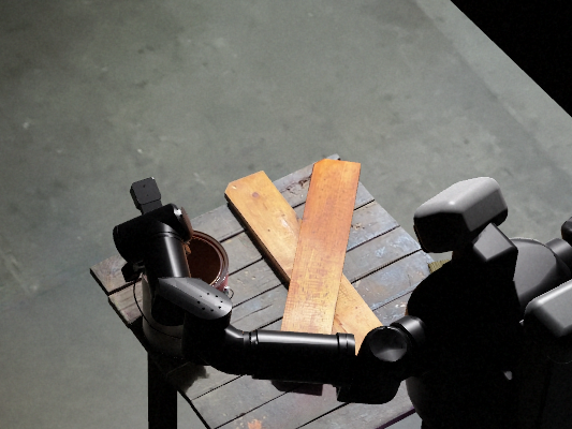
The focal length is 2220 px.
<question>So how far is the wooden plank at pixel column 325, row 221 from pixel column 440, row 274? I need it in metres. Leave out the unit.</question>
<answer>0.8</answer>
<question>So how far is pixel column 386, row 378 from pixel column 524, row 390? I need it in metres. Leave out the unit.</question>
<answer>0.2</answer>
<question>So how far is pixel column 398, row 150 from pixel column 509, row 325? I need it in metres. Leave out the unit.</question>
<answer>2.1</answer>
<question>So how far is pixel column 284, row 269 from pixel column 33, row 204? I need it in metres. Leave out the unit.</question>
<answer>1.4</answer>
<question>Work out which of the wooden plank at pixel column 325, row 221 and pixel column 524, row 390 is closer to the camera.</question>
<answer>pixel column 524, row 390</answer>
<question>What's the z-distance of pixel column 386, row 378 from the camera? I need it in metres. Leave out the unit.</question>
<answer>3.7</answer>
